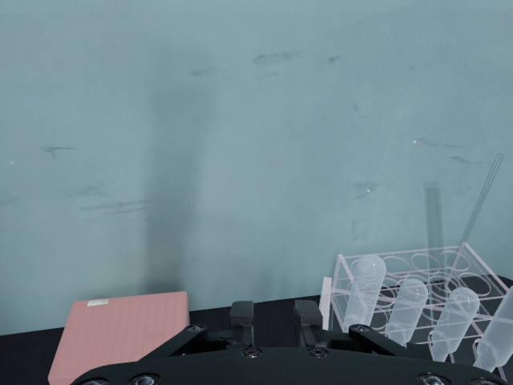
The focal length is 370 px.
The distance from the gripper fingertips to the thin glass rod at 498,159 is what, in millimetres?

344 mm

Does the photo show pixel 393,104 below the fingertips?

no

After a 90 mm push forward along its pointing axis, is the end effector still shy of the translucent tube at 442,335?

no

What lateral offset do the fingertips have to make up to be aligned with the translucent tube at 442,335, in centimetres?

8.9 cm right

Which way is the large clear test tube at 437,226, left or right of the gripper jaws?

right

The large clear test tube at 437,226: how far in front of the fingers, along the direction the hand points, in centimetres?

20.9 cm

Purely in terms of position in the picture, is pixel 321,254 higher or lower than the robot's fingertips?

higher

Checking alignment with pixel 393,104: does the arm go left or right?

right

